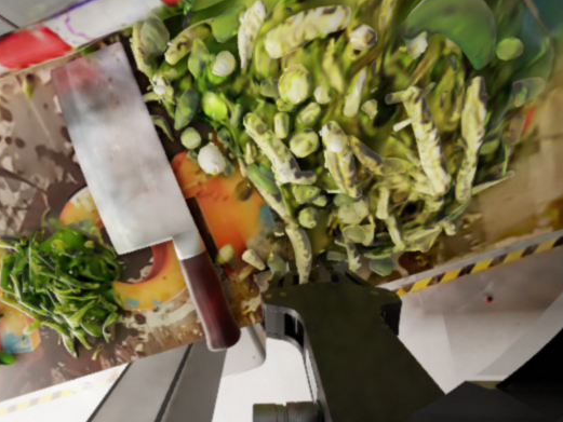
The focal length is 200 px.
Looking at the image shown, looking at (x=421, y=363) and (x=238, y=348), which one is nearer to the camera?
(x=238, y=348)

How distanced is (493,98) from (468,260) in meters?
1.211

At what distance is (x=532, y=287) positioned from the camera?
1.146 metres

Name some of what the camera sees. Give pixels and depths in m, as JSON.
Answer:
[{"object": "cleaver", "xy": [116, 112], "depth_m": 0.169}]

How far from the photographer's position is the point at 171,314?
0.210 meters

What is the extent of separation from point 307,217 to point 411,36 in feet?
0.476

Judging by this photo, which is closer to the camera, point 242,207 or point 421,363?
point 242,207

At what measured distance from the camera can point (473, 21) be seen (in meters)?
0.150

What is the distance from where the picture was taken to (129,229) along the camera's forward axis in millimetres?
183

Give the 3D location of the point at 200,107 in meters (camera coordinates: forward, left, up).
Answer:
(0.167, 0.072, 0.088)

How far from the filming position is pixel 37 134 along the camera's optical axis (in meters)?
0.168

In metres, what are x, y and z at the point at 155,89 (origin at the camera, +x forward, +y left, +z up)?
(0.157, 0.107, 0.101)

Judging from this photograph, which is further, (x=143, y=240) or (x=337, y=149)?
(x=143, y=240)

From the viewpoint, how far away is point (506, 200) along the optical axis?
22.7 cm

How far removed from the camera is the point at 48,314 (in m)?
0.180

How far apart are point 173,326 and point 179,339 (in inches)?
0.71

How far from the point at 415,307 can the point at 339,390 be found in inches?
50.83

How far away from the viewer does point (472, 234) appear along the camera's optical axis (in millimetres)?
230
